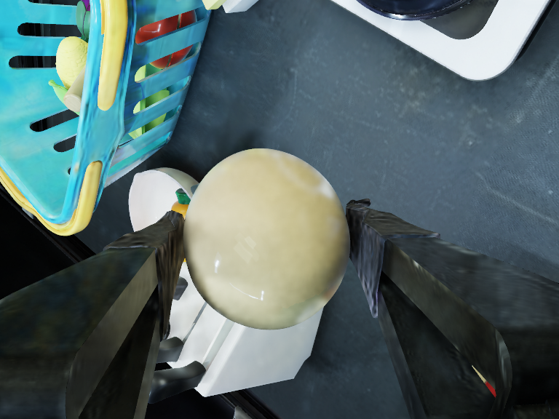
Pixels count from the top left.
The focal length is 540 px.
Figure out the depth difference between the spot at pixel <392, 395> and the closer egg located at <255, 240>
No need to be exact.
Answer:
0.32 meters
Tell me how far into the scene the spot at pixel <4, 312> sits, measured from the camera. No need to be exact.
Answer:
0.08 meters
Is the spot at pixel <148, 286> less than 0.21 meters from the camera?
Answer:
yes
